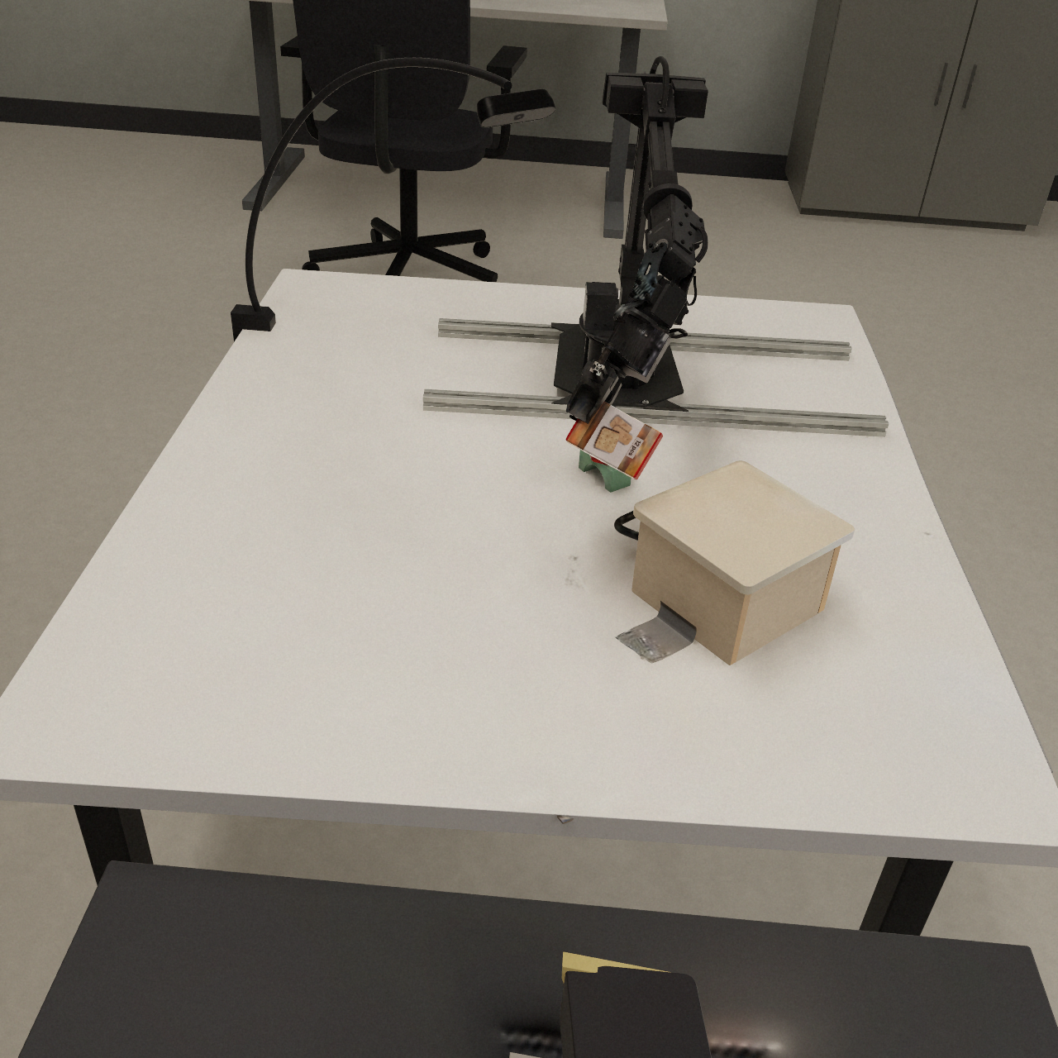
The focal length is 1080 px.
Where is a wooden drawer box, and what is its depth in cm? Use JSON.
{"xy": [774, 580], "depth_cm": 94.4}
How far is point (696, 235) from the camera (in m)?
1.025
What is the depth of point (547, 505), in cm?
118.9
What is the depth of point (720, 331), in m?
1.575
